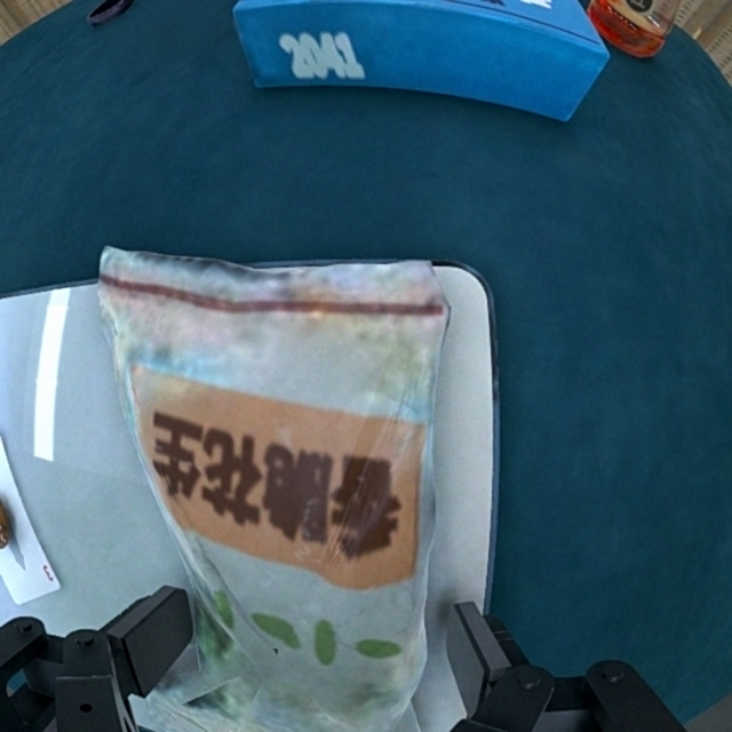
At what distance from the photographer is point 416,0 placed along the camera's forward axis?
0.291 feet

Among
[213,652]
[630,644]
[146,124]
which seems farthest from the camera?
[146,124]

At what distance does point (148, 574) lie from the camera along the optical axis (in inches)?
4.22

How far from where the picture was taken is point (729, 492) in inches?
4.59

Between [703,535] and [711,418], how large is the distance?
0.202 feet

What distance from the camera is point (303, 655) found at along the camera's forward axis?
0.074 meters

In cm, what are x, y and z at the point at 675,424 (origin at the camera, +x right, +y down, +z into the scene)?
(14.0, 2.7, 12.1)

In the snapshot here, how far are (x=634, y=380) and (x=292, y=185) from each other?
16.2 cm

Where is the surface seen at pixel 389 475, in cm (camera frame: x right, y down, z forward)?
(0.6, 2.7, 8.7)

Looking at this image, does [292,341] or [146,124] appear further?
[146,124]

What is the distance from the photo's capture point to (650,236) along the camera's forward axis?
0.434ft

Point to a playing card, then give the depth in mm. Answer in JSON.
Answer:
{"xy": [34, 585], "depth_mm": 103}

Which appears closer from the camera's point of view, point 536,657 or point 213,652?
point 213,652

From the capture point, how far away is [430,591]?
108mm

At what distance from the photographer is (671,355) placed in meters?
0.125

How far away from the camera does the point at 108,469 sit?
0.367ft

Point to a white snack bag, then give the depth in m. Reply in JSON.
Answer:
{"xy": [216, 355], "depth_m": 0.095}

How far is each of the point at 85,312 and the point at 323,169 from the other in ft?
0.381

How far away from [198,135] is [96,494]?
165 mm
